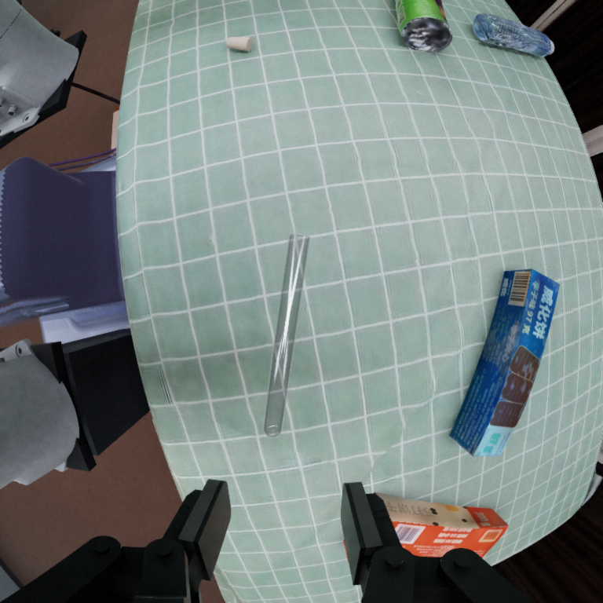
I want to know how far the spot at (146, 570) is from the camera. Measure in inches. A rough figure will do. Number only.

2

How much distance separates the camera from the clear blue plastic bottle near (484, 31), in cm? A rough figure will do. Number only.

24

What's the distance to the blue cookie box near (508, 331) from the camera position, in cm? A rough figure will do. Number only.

25

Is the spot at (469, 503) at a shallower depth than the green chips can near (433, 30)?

nope

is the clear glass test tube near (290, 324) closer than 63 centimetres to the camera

yep

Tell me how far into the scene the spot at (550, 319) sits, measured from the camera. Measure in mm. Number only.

238

